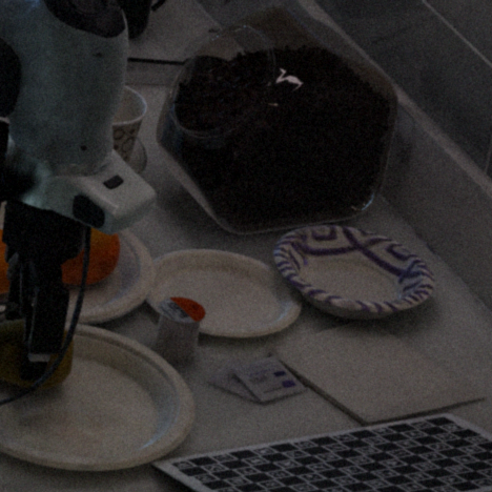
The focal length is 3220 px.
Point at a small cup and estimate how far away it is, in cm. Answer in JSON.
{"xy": [173, 321], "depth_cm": 284.9}
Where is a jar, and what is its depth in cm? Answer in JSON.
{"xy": [315, 150], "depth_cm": 305.3}
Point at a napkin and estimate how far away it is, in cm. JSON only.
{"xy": [386, 392], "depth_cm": 287.1}
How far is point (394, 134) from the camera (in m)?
3.15
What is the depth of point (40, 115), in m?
2.63
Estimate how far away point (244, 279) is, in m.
3.01
